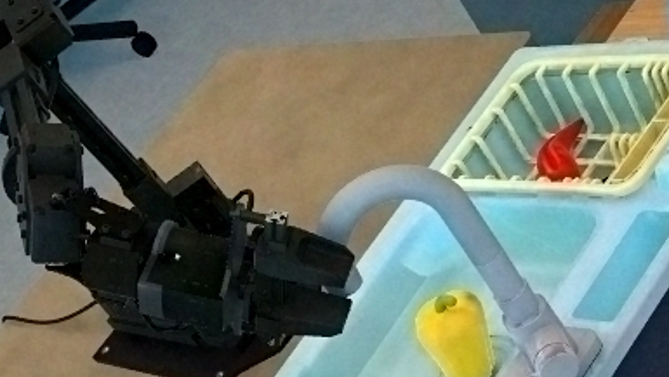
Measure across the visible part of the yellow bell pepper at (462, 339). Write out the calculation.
Actual span ≈ 4.3 cm
Edge pixels: (429, 354), (488, 328)
Span in the image = √((488 - 429)² + (354 - 328)²) = 64 px
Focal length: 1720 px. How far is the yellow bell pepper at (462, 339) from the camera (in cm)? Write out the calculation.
Depth = focal length · actual span / span in the image = 1720 · 4.3 / 64 = 115.6 cm
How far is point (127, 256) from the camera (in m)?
0.945
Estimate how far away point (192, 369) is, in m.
1.475
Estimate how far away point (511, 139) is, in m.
1.290
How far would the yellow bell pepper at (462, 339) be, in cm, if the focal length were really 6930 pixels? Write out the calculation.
Depth = focal length · actual span / span in the image = 6930 · 4.3 / 64 = 465.6 cm
